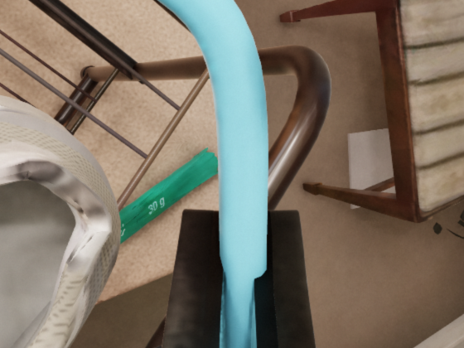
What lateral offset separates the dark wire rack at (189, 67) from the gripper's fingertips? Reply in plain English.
Roughly 36 millimetres to the left for the dark wire rack at (189, 67).
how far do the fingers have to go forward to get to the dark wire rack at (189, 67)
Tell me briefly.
262 millimetres ahead.
